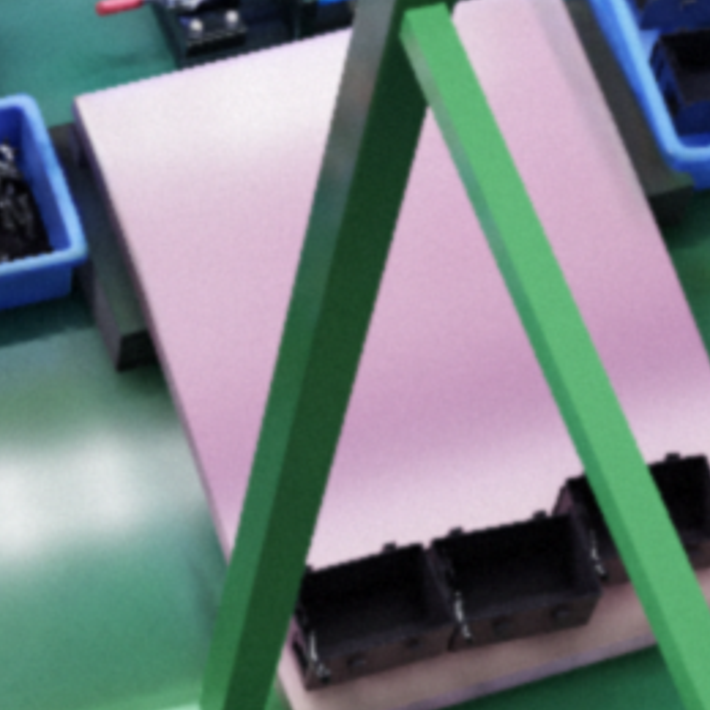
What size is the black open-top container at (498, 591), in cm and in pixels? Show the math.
Physical size ~ 12.9 cm
Opposite edges: (443, 592), (592, 561)
Apparent size = sqrt((592 - 443)**2 + (592 - 561)**2) = 152 px
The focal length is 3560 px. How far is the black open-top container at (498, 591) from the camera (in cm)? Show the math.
Depth = focal length * physical size / apparent size = 3560 * 12.9 / 152 = 302.1 cm
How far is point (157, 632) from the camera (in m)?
2.902
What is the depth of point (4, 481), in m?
2.973
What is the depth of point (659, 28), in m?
3.276
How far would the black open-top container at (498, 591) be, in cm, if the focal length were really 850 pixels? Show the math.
Depth = focal length * physical size / apparent size = 850 * 12.9 / 152 = 72.1 cm
